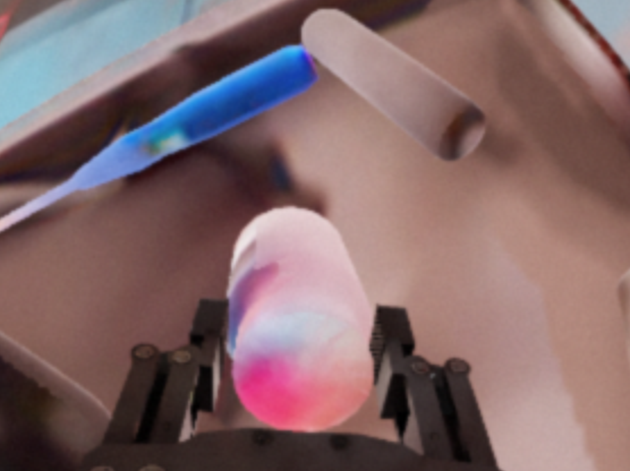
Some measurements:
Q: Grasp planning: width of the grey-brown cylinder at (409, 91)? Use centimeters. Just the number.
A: 3.2
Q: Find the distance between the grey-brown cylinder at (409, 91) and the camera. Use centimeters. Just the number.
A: 28.9
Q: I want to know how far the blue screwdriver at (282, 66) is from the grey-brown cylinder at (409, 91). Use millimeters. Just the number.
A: 91
